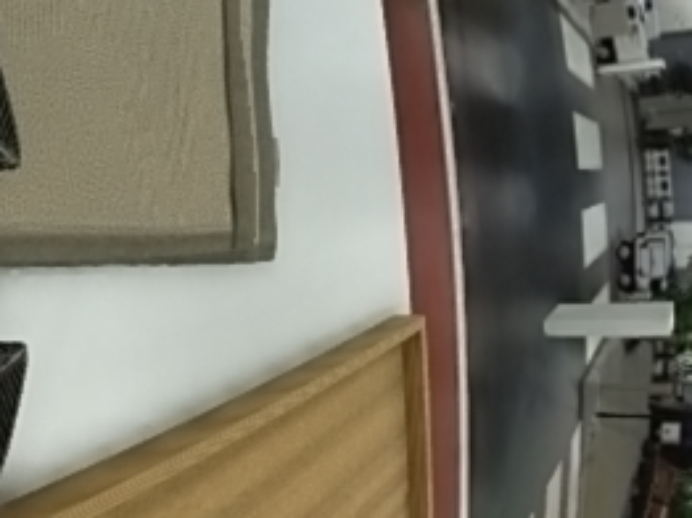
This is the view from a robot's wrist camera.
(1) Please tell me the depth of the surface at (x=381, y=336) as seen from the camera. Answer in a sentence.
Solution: The camera's distance to the surface at (x=381, y=336) comes out to 45.2 cm.
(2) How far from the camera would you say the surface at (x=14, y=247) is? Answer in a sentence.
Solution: From the viewpoint of this photo, the surface at (x=14, y=247) is 22.4 cm away.
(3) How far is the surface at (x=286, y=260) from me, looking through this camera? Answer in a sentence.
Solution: In this image, the depth of the surface at (x=286, y=260) is roughly 39.1 cm.
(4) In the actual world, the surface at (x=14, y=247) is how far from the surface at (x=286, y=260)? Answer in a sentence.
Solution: The Euclidean distance from the surface at (x=14, y=247) to the surface at (x=286, y=260) measures 18.6 cm.
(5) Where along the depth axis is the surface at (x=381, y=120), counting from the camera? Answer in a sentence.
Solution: The camera sees the surface at (x=381, y=120) at a depth of 50.6 cm.
